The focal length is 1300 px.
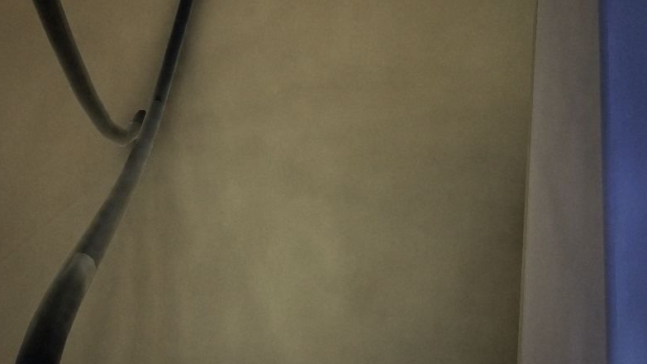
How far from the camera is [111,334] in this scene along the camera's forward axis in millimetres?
443

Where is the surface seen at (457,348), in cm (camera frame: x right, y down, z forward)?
(4.5, 5.7, 44.3)

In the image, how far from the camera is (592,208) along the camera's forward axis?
17.5 cm

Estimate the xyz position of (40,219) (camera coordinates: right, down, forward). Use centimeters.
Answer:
(-10.6, 1.4, 48.5)

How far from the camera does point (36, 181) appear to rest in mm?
501

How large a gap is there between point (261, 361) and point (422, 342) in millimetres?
55

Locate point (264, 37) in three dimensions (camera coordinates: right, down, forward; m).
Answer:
(-0.026, -0.064, 0.577)

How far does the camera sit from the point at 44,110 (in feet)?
1.754

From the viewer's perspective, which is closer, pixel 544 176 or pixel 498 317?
pixel 544 176

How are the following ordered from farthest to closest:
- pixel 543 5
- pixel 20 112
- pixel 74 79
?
pixel 20 112 → pixel 543 5 → pixel 74 79

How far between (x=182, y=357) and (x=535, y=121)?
14.1cm

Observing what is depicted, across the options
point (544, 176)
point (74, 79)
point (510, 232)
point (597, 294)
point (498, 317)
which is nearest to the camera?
point (597, 294)

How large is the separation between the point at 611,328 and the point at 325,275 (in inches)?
12.83

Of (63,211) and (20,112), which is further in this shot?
(20,112)

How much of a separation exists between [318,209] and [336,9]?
0.135 meters

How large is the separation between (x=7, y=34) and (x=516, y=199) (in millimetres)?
238

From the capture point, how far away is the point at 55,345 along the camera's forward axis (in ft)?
0.623

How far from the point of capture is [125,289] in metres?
0.460

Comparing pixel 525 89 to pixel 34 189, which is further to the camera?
pixel 525 89

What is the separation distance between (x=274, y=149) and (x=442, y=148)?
67mm

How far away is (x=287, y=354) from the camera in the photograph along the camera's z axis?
439 mm

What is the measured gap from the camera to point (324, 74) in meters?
0.557

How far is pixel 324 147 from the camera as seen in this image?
0.521 metres
